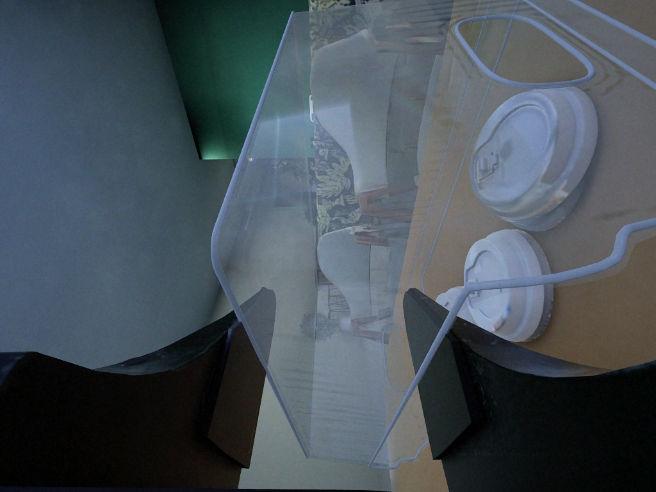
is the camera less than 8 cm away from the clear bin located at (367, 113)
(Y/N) N
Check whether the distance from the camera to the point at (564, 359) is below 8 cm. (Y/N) N
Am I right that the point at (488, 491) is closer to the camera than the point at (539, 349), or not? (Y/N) Y
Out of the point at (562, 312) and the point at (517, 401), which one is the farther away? point at (562, 312)
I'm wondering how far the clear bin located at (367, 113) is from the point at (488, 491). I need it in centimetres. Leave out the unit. 11.2
